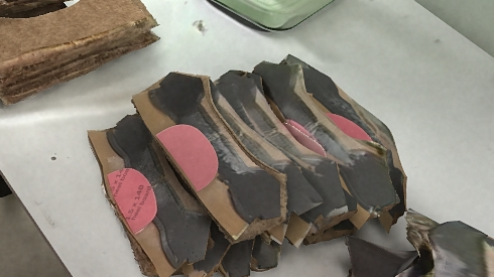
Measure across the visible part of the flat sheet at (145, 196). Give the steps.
Physical span ≈ 11.4 cm
Edges: (115, 211), (179, 181)
Span in pixels = √((179 − 115)² + (211 − 181)²) = 71 px
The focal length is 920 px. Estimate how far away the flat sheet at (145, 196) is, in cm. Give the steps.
Depth = focal length × physical span ÷ span in pixels = 920 × 11.4 ÷ 71 = 147.7 cm
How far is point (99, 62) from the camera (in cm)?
175.3
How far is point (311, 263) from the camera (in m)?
1.438
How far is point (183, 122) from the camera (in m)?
1.507
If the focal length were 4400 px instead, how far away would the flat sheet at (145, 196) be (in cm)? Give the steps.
Depth = focal length × physical span ÷ span in pixels = 4400 × 11.4 ÷ 71 = 706.5 cm
